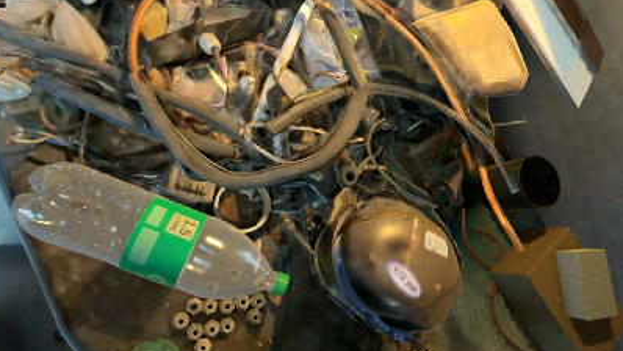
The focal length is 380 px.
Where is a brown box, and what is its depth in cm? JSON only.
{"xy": [531, 296], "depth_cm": 68.8}
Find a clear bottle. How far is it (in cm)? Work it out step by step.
Location: (154, 235)
Endpoints: (33, 192), (276, 280)
Size in the image = √((276 − 33)² + (280 − 192)²) = 258 px
Actual size ≈ 31.5 cm
Depth = focal length × actual size ÷ size in the image = 380 × 31.5 ÷ 258 = 46.4 cm
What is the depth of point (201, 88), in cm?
60.8
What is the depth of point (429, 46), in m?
0.557
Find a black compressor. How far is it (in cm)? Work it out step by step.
Location: (382, 249)
Endpoints: (319, 234), (442, 296)
Size in the image = √((442 − 319)² + (296 − 234)²) = 138 px
Actual size ≈ 18.3 cm
Depth = focal length × actual size ÷ size in the image = 380 × 18.3 ÷ 138 = 50.4 cm
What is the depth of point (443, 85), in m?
0.536
